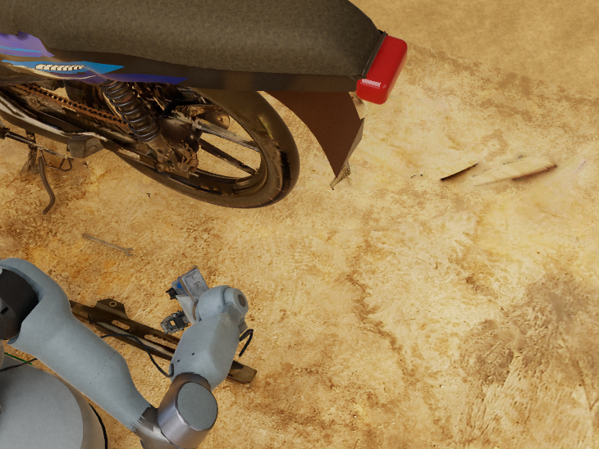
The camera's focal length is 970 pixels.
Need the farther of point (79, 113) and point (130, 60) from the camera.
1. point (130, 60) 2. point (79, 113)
2. point (79, 113)
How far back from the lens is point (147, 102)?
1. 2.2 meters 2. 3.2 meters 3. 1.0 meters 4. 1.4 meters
1. 2.2 meters
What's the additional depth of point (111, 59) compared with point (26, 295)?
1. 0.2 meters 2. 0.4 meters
1. 0.2 meters
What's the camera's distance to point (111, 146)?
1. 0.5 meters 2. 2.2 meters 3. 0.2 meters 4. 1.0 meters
2. 2.2 meters
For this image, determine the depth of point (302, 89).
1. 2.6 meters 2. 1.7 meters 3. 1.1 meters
2. 1.7 meters
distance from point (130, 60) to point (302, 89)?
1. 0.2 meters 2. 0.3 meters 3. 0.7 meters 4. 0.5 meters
2. 0.3 meters
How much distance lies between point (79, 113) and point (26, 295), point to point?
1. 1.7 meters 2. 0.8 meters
2. 0.8 meters
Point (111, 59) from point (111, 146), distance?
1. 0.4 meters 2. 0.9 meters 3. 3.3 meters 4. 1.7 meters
1. 0.4 meters
